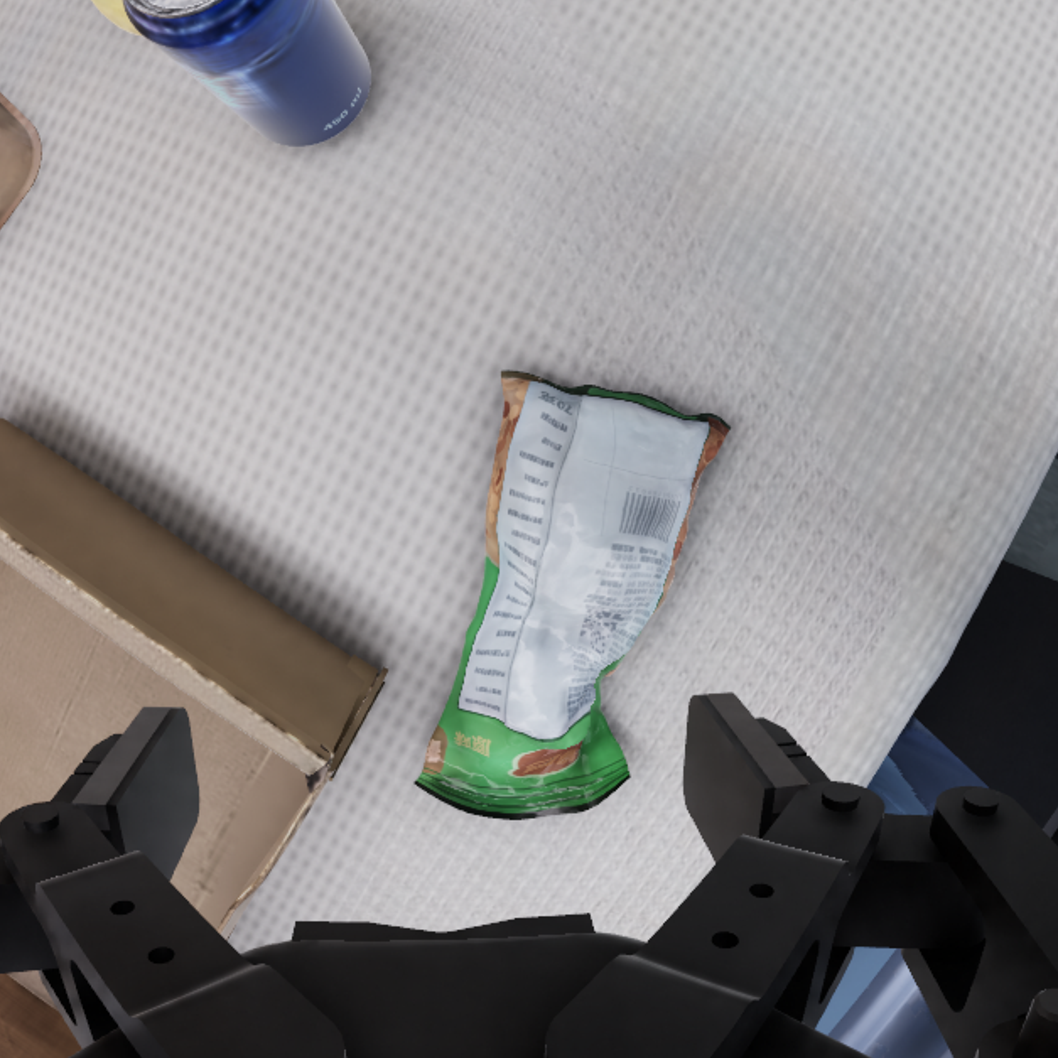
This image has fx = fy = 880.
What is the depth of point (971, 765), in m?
0.510
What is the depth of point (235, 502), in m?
0.423
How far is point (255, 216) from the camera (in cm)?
40.5
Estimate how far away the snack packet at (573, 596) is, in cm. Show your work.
True span ≈ 20.1 cm
Opposite edges: (526, 819), (617, 391)
Span in pixels = sqrt((617 - 526)^2 + (819 - 391)^2) = 438 px
Depth = focal length * true span / span in pixels = 880 * 20.1 / 438 = 40.4 cm
